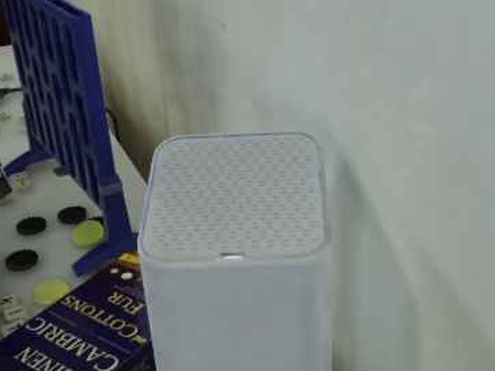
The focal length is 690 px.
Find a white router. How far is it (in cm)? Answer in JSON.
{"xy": [265, 367], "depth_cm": 38.2}
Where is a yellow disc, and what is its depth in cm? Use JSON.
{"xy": [50, 295], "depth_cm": 63.9}
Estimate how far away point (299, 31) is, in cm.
46.3
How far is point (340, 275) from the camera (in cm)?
48.6
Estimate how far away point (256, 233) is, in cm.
36.4
